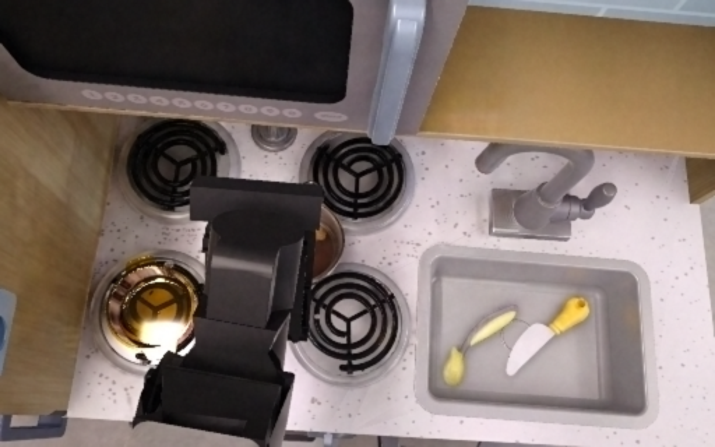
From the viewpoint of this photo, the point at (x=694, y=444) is 67 cm away.
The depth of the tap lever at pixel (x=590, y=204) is 67 cm.
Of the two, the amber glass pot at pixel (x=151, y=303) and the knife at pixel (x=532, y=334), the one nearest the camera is the amber glass pot.
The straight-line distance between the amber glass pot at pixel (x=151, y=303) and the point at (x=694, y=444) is 59 cm.
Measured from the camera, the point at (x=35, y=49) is 42 cm away.
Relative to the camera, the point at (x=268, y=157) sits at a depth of 74 cm.
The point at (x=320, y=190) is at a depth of 45 cm.
